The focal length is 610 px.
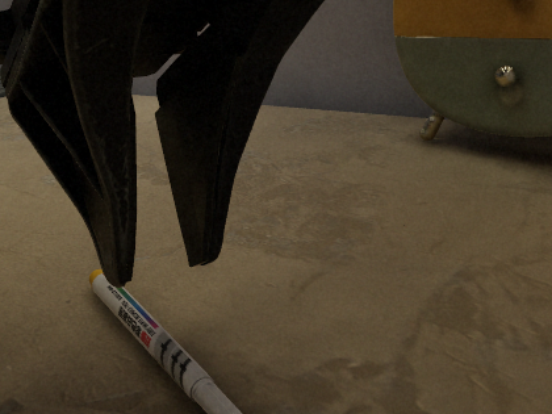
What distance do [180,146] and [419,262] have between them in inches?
6.34

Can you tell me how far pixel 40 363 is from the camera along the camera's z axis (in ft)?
0.78

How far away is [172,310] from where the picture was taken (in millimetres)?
277

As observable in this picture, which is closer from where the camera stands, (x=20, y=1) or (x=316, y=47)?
(x=20, y=1)

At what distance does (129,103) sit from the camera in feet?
0.59

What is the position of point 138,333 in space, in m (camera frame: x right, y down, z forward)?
(-0.055, 0.050, 0.246)

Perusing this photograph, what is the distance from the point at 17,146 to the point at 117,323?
0.32m

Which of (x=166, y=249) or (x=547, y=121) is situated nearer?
(x=166, y=249)

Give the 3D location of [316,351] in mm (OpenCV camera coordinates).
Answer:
(16, 58, 251)

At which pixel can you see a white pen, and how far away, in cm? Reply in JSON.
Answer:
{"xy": [146, 330], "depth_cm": 24.3}

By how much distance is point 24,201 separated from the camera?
40.1cm

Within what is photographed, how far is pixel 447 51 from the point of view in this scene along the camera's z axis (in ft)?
1.74

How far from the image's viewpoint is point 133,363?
23.9 cm

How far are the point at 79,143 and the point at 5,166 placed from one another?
30.6cm

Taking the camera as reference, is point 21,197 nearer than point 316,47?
Yes

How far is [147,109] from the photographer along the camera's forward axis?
68.3cm

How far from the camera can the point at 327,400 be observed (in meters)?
0.22

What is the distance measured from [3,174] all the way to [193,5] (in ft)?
1.03
